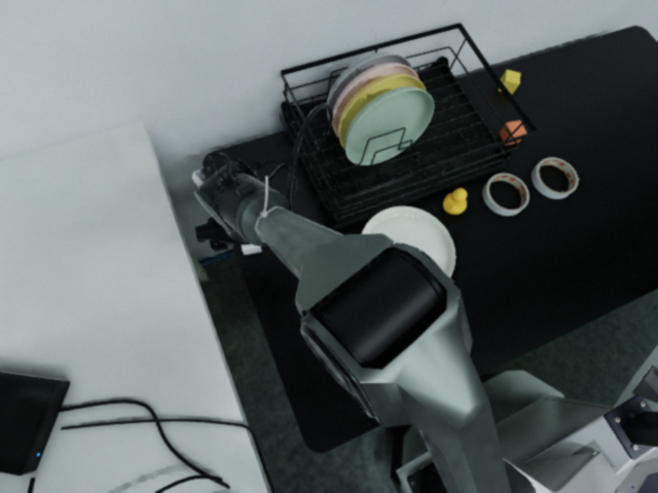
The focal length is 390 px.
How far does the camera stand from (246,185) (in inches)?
14.47

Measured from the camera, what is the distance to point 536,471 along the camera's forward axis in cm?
70.1

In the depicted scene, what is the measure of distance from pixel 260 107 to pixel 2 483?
2.360ft

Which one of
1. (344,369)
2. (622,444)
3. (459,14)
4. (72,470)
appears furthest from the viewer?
(459,14)

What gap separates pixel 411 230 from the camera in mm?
769

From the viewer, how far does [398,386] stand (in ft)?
0.77

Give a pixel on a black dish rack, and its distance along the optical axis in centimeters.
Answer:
(466, 34), 80.5 centimeters

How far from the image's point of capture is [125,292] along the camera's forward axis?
0.59 metres

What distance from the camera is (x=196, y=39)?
60.8cm

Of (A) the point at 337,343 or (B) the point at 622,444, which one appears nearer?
(A) the point at 337,343

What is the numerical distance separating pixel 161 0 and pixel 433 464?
72.4cm

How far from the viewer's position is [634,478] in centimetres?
58.2

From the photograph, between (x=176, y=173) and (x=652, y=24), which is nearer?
(x=176, y=173)

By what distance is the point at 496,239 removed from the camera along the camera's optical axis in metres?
0.78

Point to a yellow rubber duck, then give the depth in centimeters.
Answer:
[459, 198], 76.5 centimeters

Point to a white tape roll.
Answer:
[536, 172]

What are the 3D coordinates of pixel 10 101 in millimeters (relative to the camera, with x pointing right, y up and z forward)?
(-467, 214, 573)

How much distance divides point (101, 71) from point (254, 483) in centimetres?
63.4

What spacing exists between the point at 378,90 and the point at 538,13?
528 mm

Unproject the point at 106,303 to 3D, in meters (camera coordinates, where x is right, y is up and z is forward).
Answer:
(-0.334, -0.086, 0.585)
